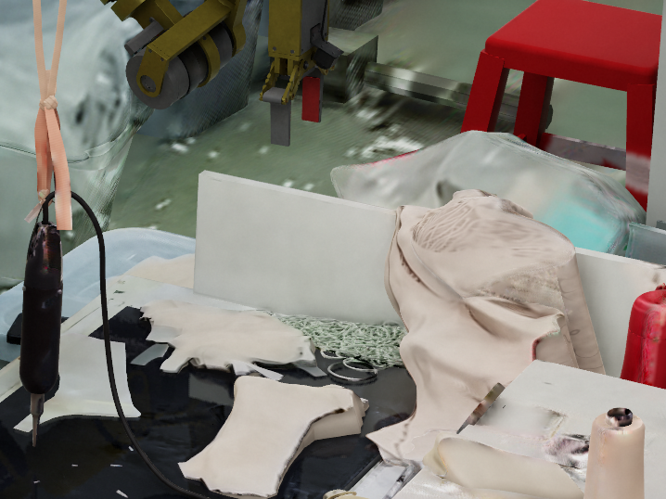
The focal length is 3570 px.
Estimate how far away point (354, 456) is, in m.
3.823
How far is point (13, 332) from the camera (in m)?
4.349
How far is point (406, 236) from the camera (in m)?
4.025
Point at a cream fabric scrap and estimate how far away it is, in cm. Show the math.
Pixel: (487, 470)
Opposite edges: (499, 490), (511, 451)
Size in pixels = √((511 − 499)² + (490 − 451)²) = 41 px
Physical size ≈ 4.0 cm
Distance from the camera = focal length × physical size / size in pixels = 3570 × 4.0 / 41 = 348.3 cm
